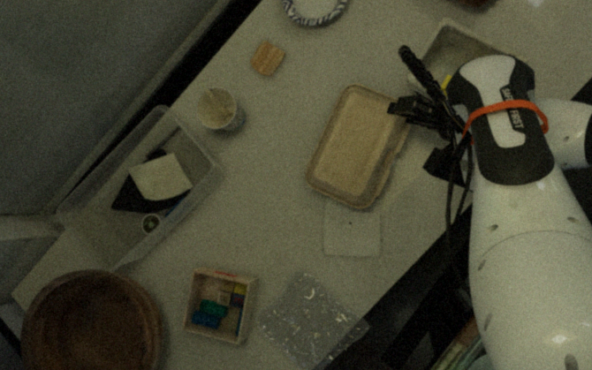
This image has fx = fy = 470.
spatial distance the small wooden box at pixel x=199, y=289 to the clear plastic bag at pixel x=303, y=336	25.8 cm
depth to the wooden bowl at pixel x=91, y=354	110.1 cm
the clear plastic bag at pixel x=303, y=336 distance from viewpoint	100.2 cm
